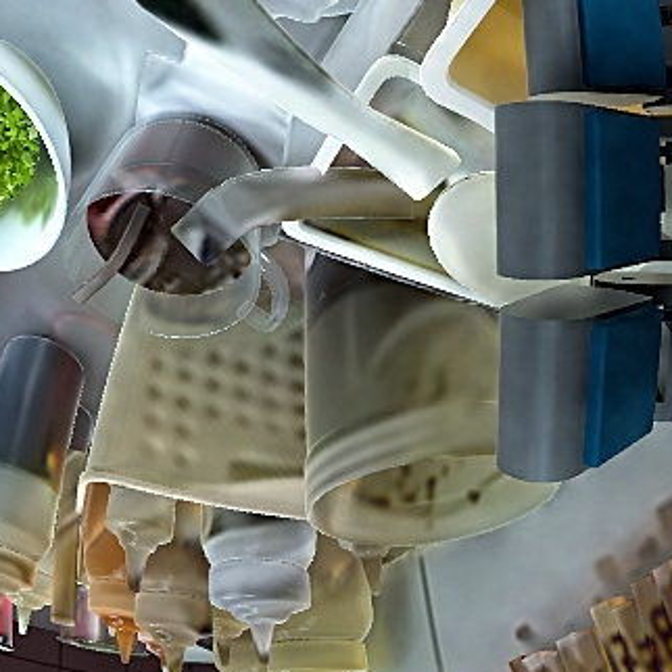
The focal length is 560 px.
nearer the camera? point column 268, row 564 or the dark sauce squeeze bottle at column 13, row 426 Point column 268, row 564.
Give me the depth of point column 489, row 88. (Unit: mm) 114mm.
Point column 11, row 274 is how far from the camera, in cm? 31.1cm.
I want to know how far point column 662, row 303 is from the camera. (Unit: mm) 87mm.
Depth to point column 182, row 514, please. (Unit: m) 0.274m.
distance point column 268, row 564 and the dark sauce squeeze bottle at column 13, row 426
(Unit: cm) 18.7cm.
